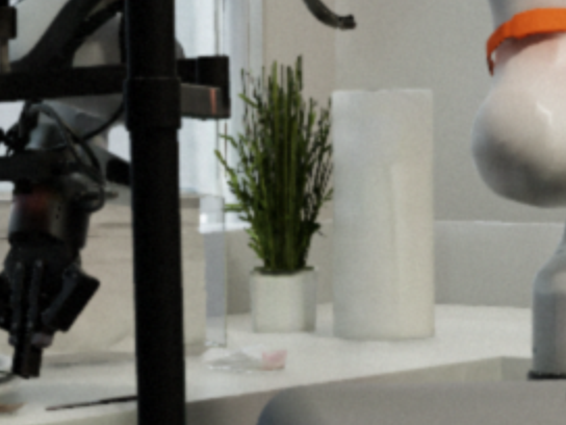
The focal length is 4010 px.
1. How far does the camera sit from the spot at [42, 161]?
about 362 centimeters
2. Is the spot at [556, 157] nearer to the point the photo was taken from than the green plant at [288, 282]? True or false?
true
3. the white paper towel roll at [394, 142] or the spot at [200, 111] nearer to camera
the spot at [200, 111]
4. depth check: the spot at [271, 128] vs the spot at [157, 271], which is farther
the spot at [271, 128]
